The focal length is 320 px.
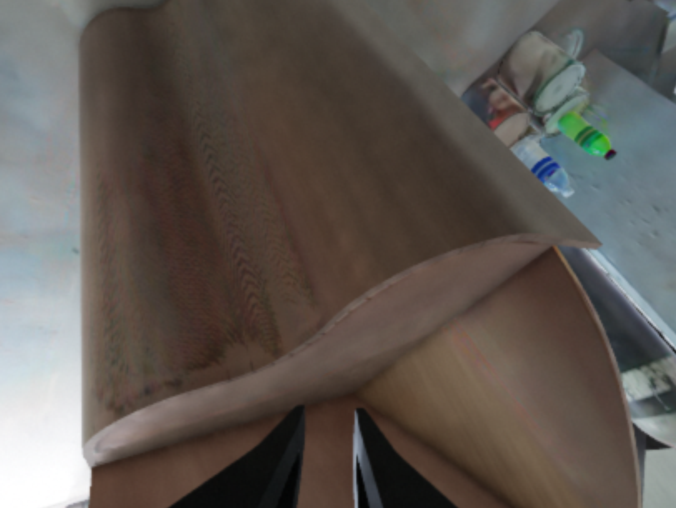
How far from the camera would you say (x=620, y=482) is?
0.253m

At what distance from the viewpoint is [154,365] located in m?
0.275

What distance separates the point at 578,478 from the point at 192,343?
390 mm

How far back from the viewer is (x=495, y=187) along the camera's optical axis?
1.007 ft

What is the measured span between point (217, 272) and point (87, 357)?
15.9 centimetres

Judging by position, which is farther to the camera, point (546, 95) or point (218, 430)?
point (546, 95)

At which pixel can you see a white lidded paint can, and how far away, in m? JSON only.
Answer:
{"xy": [533, 69], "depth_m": 1.091}

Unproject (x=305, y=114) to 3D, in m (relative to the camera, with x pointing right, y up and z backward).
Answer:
(-0.035, 0.140, -0.352)

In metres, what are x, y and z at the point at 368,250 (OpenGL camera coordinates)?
(0.024, 0.000, -0.254)

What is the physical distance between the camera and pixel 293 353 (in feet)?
0.940

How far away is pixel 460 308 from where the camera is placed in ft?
1.227

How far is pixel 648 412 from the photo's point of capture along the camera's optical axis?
96.6 cm

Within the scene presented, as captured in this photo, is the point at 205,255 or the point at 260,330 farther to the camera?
the point at 205,255

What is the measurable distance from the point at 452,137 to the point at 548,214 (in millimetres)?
128

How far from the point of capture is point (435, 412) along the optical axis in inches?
16.10

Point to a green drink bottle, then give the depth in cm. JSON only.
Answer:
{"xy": [600, 144], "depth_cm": 111.7}

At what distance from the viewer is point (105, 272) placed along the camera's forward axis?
0.348 m

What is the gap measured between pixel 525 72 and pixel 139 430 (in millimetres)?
1356

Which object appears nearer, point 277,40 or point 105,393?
point 105,393
